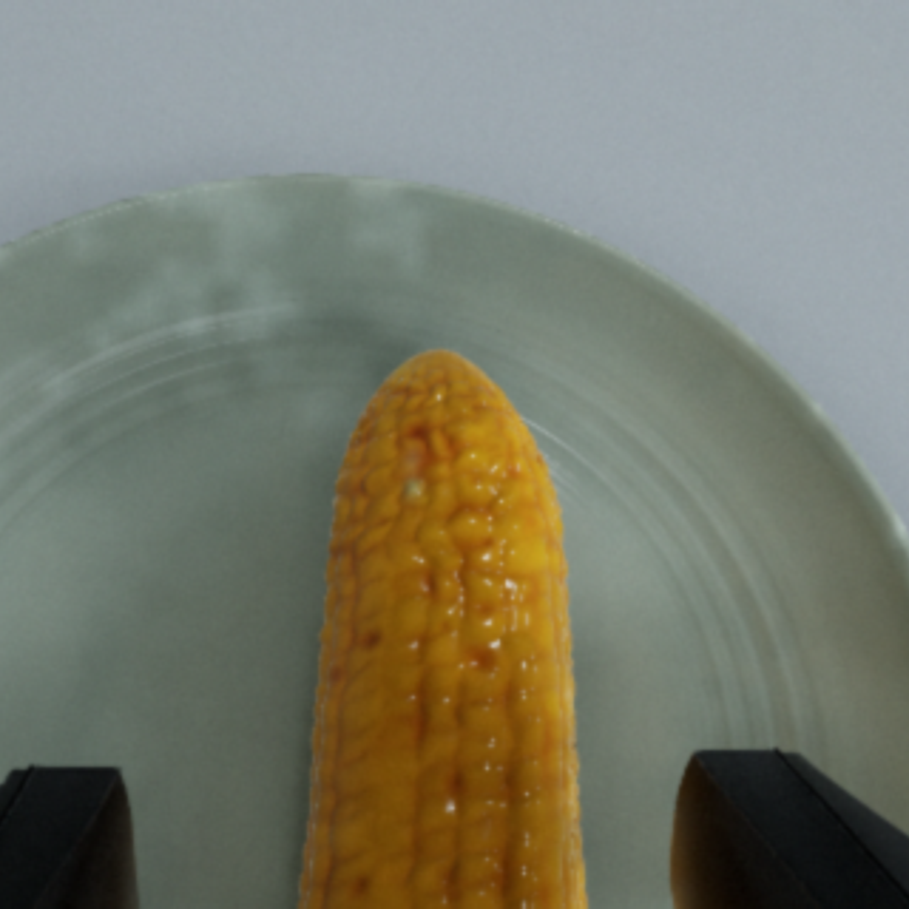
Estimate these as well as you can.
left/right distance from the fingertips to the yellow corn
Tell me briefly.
0.006 meters right, more or less.
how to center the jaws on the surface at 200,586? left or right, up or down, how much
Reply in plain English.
Needs 0.035 meters left and 0.008 meters up to point at the surface at 200,586.
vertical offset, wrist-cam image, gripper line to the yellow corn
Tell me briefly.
0.011 meters up relative to the gripper axis.
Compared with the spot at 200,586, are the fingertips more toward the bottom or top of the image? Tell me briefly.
The fingertips are nearer the bottom of the image than the spot at 200,586.
